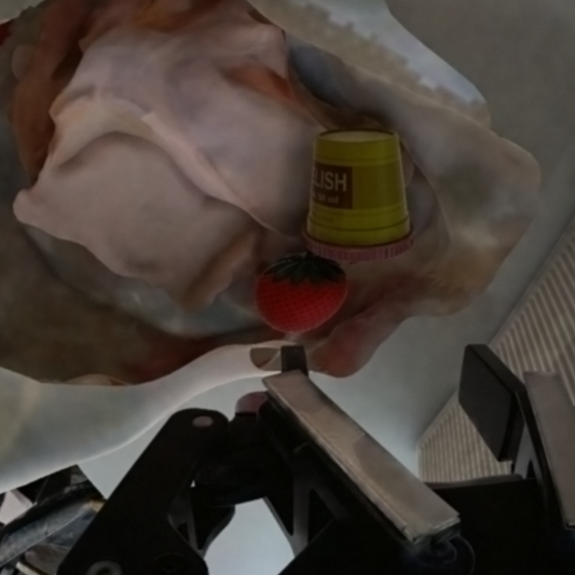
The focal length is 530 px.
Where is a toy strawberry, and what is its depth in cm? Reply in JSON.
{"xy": [296, 292], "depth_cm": 23.8}
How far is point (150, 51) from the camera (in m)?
0.175
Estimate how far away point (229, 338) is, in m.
0.382
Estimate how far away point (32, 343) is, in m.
0.343
